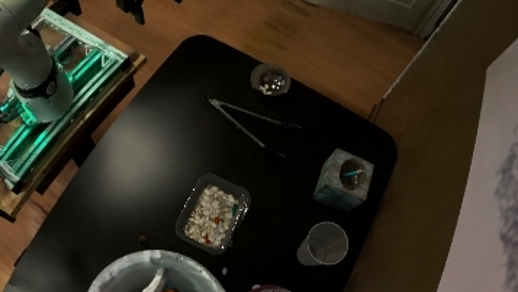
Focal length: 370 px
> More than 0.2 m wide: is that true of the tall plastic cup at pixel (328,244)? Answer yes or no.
no
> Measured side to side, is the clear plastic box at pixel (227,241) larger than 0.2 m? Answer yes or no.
no
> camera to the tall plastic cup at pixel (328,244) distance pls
0.913 m
